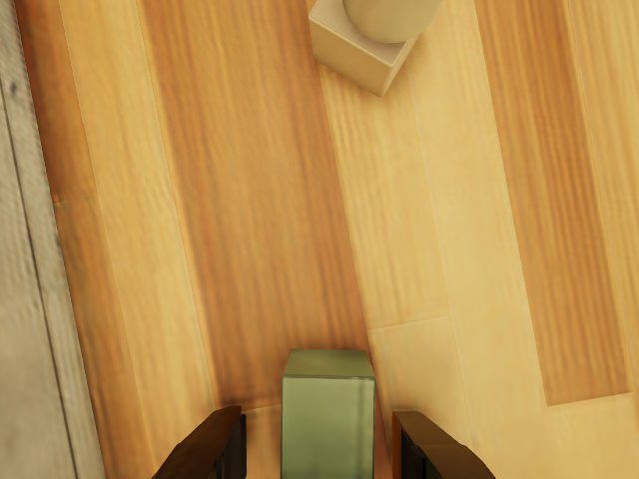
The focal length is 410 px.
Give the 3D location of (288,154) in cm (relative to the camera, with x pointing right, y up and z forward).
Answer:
(-1.2, 3.1, 15.1)

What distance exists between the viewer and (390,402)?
152 mm

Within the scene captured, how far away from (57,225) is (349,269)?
111 millimetres

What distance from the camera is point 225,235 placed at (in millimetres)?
152

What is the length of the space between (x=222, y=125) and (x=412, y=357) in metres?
0.111

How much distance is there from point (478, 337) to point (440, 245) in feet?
0.120

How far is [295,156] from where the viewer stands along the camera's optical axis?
150mm

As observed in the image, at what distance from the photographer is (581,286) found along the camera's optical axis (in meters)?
0.149

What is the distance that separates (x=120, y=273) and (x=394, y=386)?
11.1cm

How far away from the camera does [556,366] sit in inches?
5.89

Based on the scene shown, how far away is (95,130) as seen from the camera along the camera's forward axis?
152 mm

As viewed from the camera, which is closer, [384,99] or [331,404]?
[331,404]

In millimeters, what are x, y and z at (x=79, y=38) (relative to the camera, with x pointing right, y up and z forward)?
(-89, 75, 152)

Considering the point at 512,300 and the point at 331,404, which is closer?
the point at 331,404

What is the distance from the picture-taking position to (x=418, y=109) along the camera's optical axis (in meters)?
0.149

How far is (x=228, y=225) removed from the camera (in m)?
0.152
